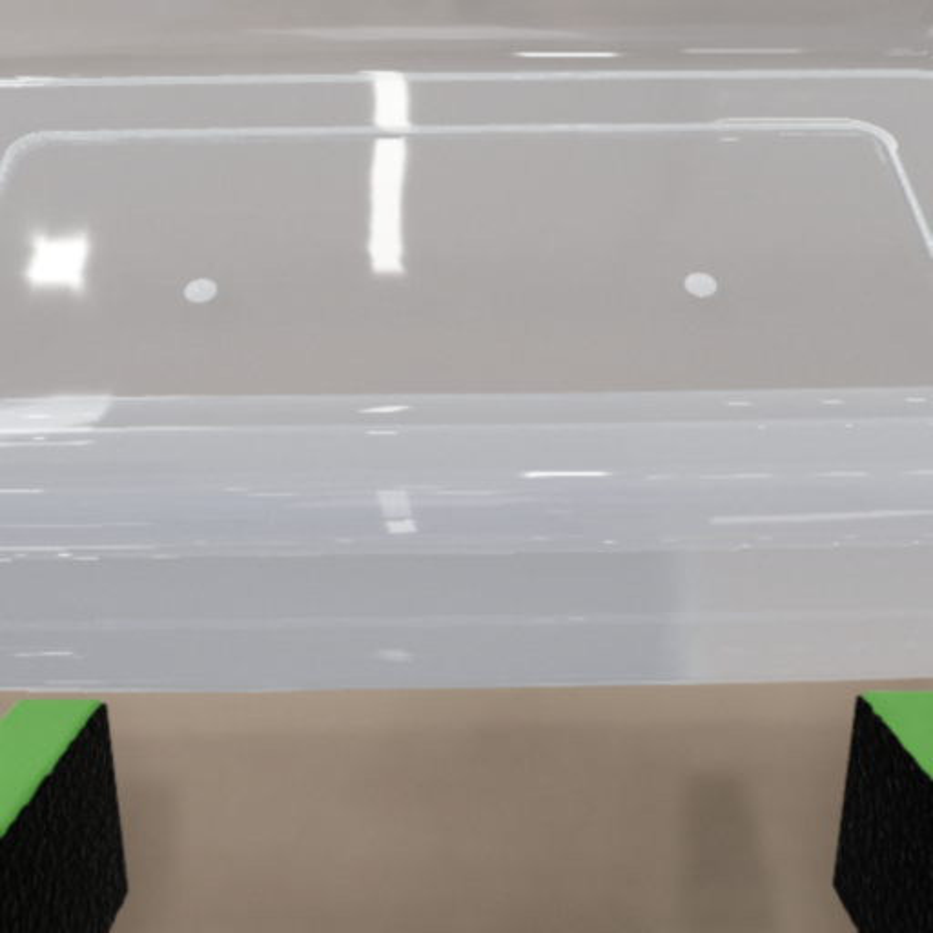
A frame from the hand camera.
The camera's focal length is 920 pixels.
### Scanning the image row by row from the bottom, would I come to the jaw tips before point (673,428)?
Yes.

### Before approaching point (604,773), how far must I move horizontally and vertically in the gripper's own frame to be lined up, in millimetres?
To center point (604,773) on the tool axis, the gripper moves 19 mm to the right and 24 mm down.

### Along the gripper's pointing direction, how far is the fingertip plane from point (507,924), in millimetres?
That'd be 16 mm.

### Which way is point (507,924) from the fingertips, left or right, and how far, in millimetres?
4 mm to the right to line up with point (507,924).

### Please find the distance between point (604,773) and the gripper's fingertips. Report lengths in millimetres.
The fingertips are 43 mm from point (604,773).

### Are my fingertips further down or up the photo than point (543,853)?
The fingertips are further up in the photo.

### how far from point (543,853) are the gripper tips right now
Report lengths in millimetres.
Estimated at 40 mm.

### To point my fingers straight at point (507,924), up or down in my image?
Nudge it down.

